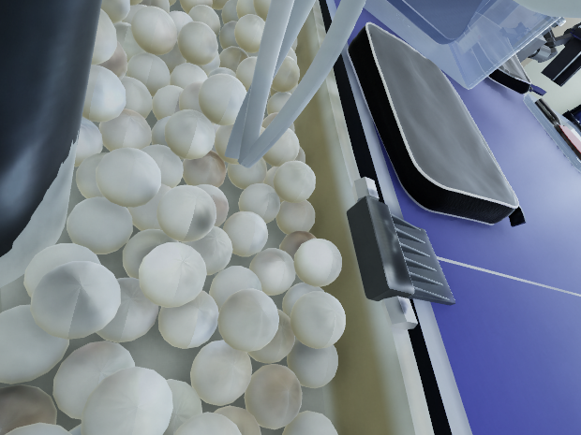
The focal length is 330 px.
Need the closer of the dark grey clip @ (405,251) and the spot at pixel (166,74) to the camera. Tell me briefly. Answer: Closer: the dark grey clip @ (405,251)
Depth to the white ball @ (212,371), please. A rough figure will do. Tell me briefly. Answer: 8 inches, roughly.
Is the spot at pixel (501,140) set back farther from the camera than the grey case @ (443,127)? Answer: Yes.
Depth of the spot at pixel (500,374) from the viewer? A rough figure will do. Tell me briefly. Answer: Estimated at 10 inches.
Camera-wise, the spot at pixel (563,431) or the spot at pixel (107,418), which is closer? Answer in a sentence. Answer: The nearer one is the spot at pixel (107,418).
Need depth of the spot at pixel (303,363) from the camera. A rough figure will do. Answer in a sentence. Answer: I'd say 9 inches.
